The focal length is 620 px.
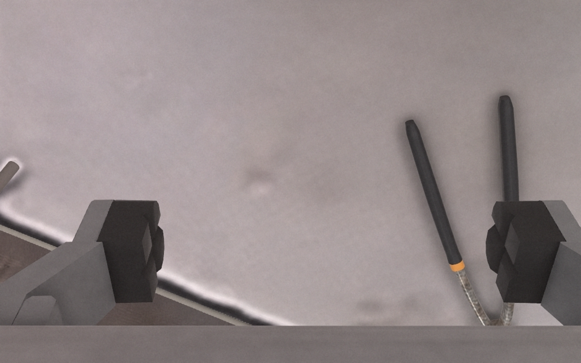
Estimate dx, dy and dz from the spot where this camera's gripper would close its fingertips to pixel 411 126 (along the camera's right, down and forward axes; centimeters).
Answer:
(6.5, -4.3, 23.0)

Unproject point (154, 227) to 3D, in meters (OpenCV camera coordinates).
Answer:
(-0.031, 0.010, 0.139)

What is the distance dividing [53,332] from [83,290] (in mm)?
31

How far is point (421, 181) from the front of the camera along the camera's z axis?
0.395m

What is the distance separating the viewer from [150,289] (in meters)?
0.135

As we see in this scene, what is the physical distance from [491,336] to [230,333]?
40 millimetres

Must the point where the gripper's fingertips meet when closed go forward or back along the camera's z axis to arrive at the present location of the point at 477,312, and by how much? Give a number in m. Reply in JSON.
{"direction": "forward", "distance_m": 0.293}

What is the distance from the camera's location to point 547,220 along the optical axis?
133 mm

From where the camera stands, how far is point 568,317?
13.1 cm

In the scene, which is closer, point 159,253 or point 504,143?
point 159,253

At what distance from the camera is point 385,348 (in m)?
0.092

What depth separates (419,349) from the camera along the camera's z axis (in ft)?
0.301

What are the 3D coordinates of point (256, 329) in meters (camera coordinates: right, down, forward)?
(-0.005, 0.023, 0.096)

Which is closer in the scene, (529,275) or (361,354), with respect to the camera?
(361,354)

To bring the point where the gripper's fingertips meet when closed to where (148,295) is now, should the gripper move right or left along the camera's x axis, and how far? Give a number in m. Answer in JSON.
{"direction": "left", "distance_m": 0.040}

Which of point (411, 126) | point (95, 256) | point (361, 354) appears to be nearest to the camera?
point (361, 354)

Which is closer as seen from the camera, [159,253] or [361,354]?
[361,354]

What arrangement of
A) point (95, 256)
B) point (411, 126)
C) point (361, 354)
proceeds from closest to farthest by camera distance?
1. point (361, 354)
2. point (95, 256)
3. point (411, 126)

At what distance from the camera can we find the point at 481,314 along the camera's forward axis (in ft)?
1.448

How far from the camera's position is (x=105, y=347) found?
92mm

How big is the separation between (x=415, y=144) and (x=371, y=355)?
302 millimetres

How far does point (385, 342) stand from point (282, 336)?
0.62 inches

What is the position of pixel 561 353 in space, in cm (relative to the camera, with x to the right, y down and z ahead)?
(4.0, 2.5, 9.1)

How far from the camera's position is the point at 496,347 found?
9.2 centimetres

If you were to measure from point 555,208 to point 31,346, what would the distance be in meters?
0.109

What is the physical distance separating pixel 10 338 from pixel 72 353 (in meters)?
0.011

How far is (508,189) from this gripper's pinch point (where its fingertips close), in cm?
27.8
